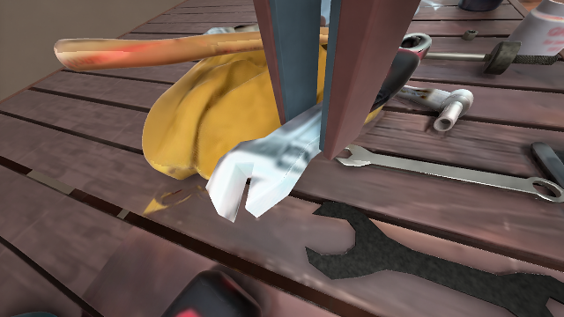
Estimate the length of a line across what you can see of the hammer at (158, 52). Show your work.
Physical size ≈ 1.9 cm
Edges: (158, 39), (159, 65)
Size in the image = √((159 − 158)² + (65 − 39)²) = 26 px
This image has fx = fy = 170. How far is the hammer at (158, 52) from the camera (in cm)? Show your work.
Depth = focal length × physical size ÷ size in the image = 170 × 1.9 ÷ 26 = 12.4 cm
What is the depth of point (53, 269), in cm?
15.5
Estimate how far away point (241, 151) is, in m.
0.08
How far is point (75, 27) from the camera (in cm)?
66.3
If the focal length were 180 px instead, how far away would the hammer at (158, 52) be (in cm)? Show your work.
Depth = focal length × physical size ÷ size in the image = 180 × 1.9 ÷ 26 = 13.2 cm
